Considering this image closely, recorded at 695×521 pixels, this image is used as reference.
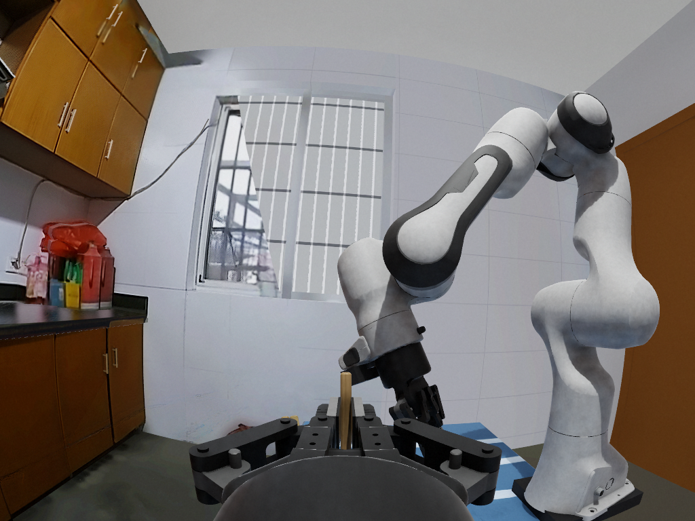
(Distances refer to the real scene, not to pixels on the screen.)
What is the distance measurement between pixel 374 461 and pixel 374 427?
6.9 centimetres

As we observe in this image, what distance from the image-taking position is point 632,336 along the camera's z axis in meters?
0.322

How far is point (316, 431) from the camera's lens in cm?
12.8

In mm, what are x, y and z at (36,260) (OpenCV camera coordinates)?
(-1685, 2, 1244)

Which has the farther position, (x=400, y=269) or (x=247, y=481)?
(x=400, y=269)

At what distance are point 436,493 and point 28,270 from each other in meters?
2.038

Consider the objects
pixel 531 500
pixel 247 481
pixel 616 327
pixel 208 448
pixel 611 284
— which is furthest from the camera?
pixel 531 500

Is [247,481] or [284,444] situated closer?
[247,481]

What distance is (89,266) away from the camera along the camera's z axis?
1451 mm

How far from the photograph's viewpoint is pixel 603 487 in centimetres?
33.9

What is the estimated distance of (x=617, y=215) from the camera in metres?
0.411

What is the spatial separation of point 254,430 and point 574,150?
61.4 cm

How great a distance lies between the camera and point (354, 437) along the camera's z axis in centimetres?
16.0

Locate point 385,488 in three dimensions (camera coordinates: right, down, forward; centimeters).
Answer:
(0.8, 4.7, 5.7)

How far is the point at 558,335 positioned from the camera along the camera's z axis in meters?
0.451

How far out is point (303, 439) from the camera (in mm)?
120

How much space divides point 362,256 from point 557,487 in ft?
1.624

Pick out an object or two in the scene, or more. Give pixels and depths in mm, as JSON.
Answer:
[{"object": "blue carton", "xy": [51, 296], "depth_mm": 1255}]
